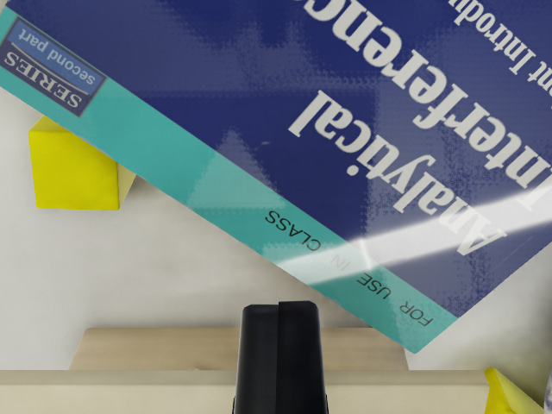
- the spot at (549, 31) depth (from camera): 19.3 cm
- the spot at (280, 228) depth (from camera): 22.6 cm
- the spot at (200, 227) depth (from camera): 27.6 cm
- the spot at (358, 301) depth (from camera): 24.2 cm
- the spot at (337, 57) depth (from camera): 19.6 cm
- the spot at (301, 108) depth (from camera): 20.4 cm
